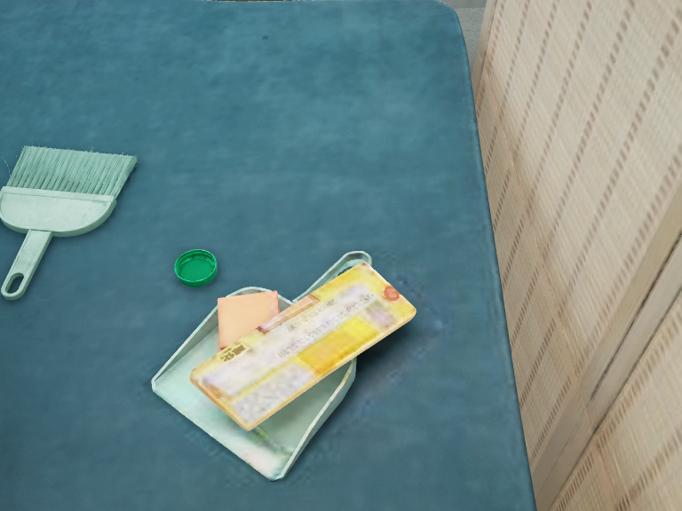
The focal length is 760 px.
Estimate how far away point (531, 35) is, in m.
0.80
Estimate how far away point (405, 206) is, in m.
0.76
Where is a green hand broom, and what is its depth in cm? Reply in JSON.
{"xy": [67, 190], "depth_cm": 76.2}
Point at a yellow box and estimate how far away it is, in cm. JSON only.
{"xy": [365, 302], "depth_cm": 62.4}
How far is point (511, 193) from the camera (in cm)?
91.8
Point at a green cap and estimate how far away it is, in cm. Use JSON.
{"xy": [198, 266], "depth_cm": 70.8}
